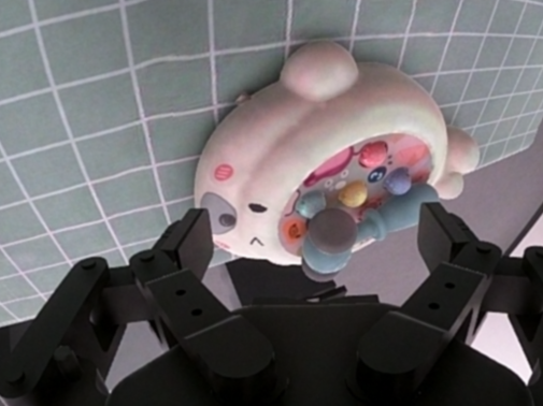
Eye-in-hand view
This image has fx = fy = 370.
### Left or right: which way must the jaws travel to line up with pixel (x=24, y=46)?
left

### What's the spacing between the jaw tips and the blue toy hammer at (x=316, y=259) in centimeters?
11.0

### Pixel (x=267, y=221) within 4.6 centimetres of the fingers' ends?
no

### How far in front of the end effector tip, along its axis, is pixel (x=24, y=46) in centimeters?
1.7

